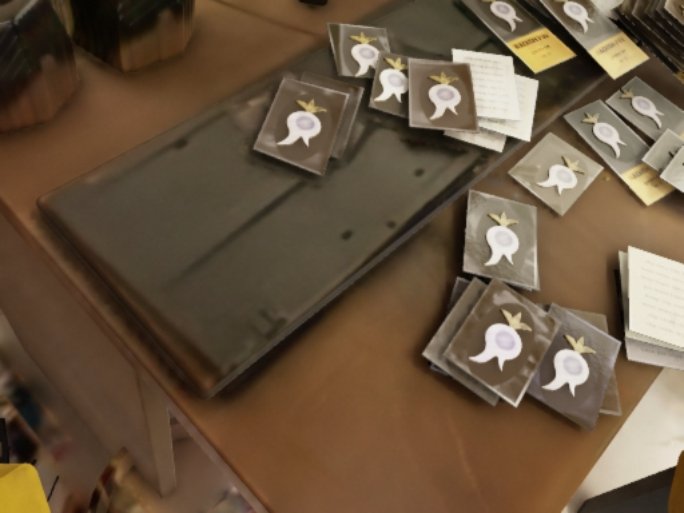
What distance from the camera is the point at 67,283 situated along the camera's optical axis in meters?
0.310

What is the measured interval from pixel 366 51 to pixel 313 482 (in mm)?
259

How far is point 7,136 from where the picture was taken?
0.336 meters

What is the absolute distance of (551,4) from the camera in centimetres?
45.2

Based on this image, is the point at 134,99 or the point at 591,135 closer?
the point at 134,99

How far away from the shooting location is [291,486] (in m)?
0.271

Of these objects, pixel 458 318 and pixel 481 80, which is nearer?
pixel 458 318

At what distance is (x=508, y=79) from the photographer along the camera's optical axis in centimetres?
39.7

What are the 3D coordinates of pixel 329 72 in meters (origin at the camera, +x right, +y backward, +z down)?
(-0.008, -0.384, -0.112)

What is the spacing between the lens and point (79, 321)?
41.4 cm

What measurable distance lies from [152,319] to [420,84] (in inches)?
8.20

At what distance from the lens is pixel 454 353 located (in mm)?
303

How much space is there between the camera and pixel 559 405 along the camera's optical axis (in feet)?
1.014

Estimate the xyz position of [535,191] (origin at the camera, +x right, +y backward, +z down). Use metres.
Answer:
(0.119, -0.387, -0.040)

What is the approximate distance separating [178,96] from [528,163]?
0.220 m

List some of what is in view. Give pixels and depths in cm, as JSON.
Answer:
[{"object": "dark grey flat panel", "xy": [190, 253], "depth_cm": 30.0}, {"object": "small clear packet", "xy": [515, 230], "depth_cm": 35.6}, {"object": "small square packet", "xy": [438, 99], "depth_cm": 36.7}]

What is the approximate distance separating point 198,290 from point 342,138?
0.124 m

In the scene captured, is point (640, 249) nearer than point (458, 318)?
No
